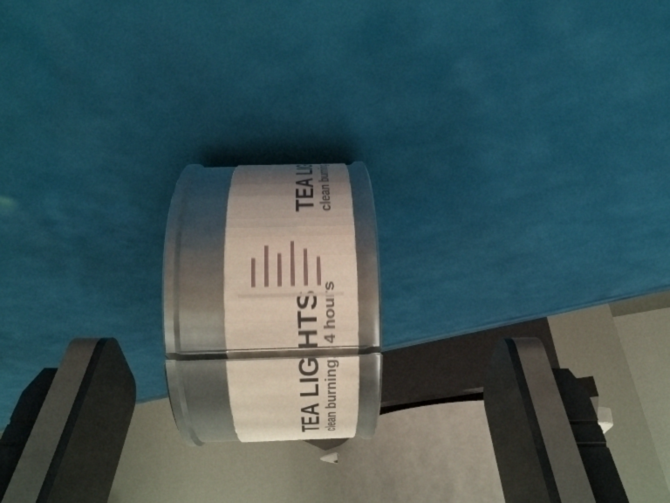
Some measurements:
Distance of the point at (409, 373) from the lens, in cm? 31.8 cm
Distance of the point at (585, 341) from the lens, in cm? 159.1 cm
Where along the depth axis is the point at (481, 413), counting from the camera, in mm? 299 mm
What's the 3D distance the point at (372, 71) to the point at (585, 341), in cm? 166.9 cm
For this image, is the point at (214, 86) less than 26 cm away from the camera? yes
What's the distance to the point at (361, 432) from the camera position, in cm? 10.9 cm
